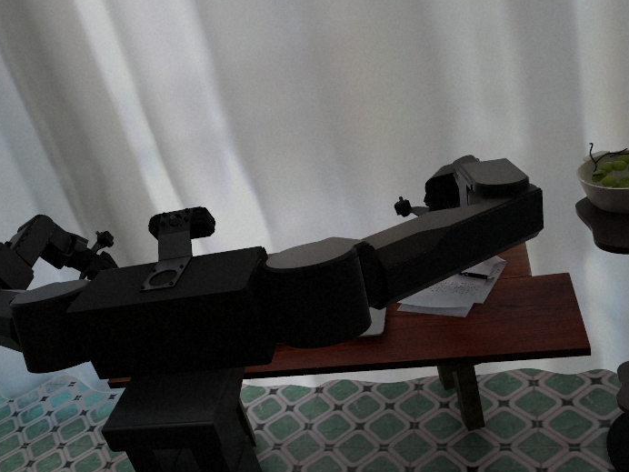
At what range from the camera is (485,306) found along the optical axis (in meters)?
1.33

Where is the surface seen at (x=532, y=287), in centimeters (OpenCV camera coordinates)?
(43.9, 10.5, 134.9)

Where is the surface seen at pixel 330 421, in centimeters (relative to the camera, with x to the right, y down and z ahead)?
(4.4, 53.4, 186.0)

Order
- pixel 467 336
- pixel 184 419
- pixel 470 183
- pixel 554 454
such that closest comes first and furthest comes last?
pixel 184 419 → pixel 470 183 → pixel 467 336 → pixel 554 454

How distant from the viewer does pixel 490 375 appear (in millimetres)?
1879

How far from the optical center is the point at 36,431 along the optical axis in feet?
7.02

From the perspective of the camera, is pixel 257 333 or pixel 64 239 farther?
pixel 64 239

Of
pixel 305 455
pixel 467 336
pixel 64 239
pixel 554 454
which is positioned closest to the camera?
pixel 467 336

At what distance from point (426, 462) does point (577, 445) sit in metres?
0.36

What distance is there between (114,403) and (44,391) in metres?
0.37

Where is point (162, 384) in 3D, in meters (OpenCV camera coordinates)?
(-0.202, 0.197, 0.840)

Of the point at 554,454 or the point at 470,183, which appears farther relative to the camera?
the point at 554,454

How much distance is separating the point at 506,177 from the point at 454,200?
31.9 cm

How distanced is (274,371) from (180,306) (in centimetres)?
55.1

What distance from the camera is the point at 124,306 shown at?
2.665 ft

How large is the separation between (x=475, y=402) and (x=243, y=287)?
1.09 metres

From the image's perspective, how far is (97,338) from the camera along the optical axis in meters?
0.85

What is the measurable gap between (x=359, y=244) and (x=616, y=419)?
3.747ft

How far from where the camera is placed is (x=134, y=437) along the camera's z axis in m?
0.79

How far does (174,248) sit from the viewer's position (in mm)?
892

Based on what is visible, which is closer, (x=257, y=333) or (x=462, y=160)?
(x=257, y=333)

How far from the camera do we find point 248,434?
1.82 m

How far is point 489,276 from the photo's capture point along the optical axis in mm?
1419
